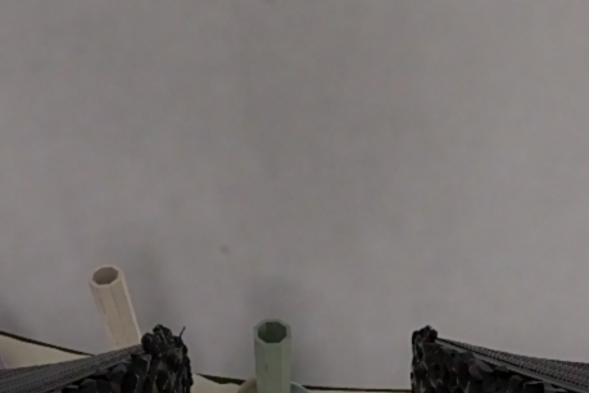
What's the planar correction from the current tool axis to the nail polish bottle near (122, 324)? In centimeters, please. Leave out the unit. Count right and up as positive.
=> -5.9, -2.0
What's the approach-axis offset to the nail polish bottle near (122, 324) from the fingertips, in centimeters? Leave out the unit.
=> 5.3
